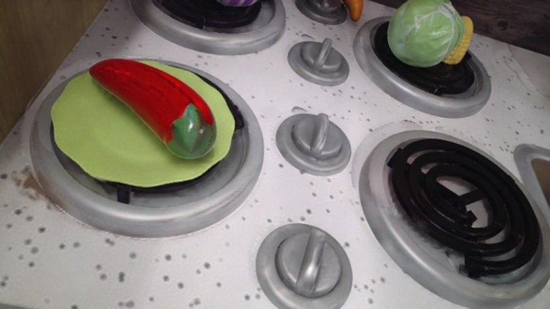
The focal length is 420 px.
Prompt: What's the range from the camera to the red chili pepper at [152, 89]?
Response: ~8.6 inches

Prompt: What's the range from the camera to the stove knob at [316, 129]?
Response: ~11.1 inches

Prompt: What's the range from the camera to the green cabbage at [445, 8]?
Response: ~13.0 inches

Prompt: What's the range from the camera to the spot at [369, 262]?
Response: ~9.7 inches

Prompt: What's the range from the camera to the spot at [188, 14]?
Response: ~13.0 inches

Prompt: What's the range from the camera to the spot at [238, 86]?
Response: ~12.5 inches

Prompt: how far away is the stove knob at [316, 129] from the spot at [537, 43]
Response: ~14.1 inches

